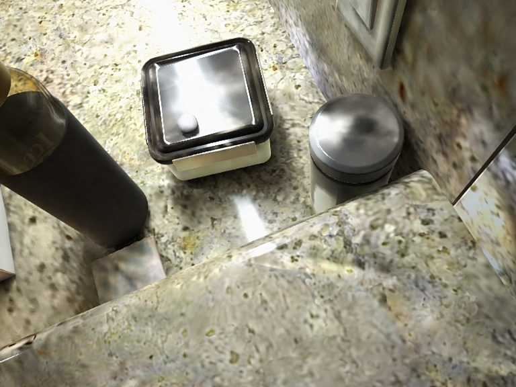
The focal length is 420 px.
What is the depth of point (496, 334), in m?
0.25
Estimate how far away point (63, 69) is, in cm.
52.7
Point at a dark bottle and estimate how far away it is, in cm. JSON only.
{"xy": [32, 145], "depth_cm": 26.6}
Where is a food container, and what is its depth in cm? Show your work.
Pixel: (193, 99)
Edge pixels: (191, 47), (219, 172)
Size in pixels = sqrt((219 - 191)^2 + (172 - 47)^2) = 128 px
True size: about 12.8 cm
Distance = focal length * true size / size in pixels = 420 * 12.8 / 128 = 42.0 cm
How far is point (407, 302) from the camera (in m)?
0.26
